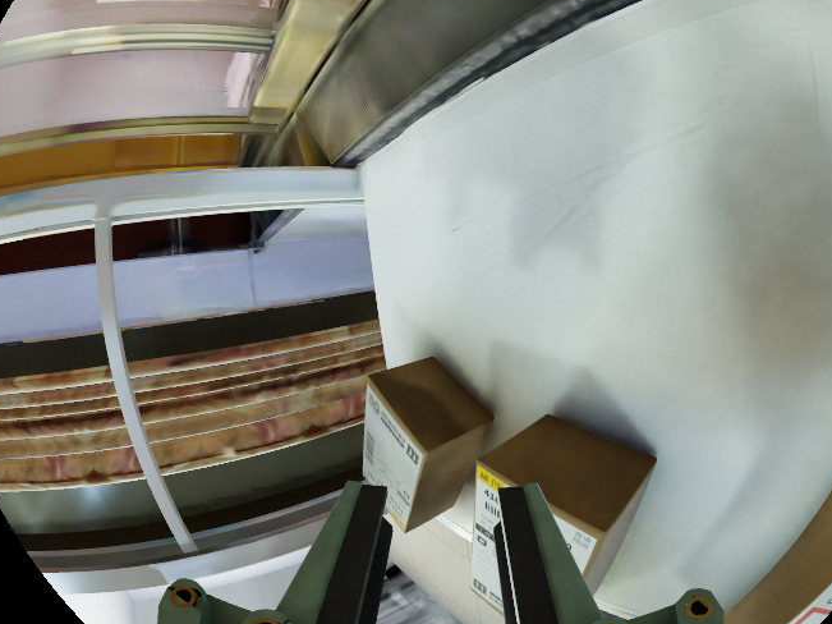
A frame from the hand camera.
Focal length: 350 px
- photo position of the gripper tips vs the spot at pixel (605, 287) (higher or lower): lower
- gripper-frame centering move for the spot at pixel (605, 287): right by 0.08 metres; up by 0.05 metres
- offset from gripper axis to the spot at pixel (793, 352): right by 0.15 metres; up by 0.04 metres
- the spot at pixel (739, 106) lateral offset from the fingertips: right by 0.13 metres
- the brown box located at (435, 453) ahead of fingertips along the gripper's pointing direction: 0.11 metres
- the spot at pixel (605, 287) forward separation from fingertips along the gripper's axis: 0.09 metres
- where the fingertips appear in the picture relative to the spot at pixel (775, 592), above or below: above
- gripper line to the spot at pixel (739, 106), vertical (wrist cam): up by 0.14 metres
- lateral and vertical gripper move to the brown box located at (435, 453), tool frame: left by 0.01 metres; down by 0.06 metres
